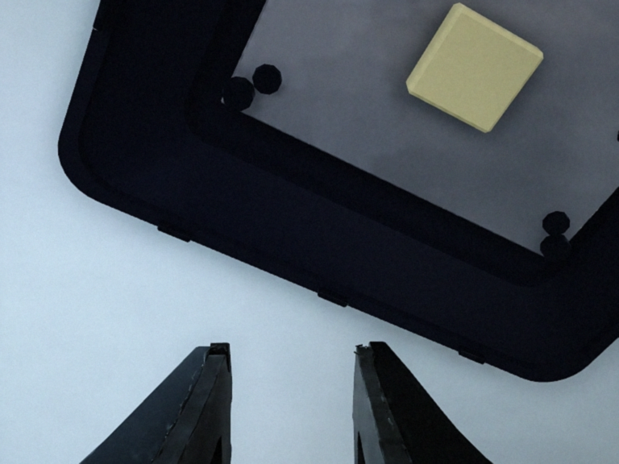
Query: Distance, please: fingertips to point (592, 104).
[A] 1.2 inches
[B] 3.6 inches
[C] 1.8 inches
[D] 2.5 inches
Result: D
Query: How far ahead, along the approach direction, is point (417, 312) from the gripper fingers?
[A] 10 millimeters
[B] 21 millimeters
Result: B
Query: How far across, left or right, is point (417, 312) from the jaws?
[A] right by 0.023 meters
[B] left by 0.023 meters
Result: A
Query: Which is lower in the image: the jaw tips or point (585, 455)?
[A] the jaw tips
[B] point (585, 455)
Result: B
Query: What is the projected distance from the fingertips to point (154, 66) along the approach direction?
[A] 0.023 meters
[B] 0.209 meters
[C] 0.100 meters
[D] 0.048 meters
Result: A
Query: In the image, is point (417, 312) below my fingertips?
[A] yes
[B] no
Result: B
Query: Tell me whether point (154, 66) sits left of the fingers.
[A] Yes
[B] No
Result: A
